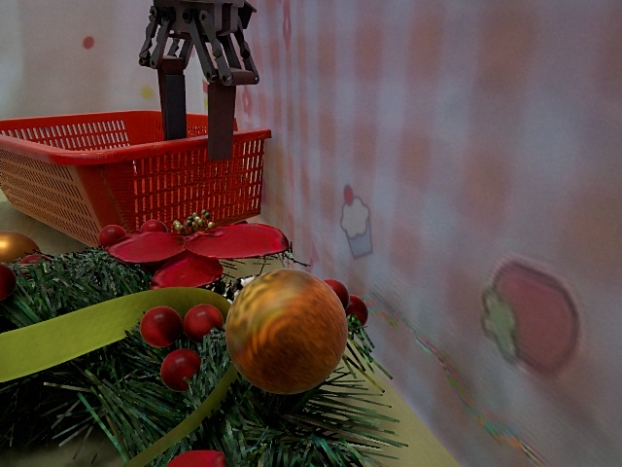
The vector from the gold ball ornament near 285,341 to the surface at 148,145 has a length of 0.277 m.
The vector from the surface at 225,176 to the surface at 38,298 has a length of 0.272 m.
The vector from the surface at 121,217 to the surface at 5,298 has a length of 0.196 m.
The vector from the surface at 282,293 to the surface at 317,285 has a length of 0.012 m.
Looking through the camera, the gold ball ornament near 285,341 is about 0.115 m away.
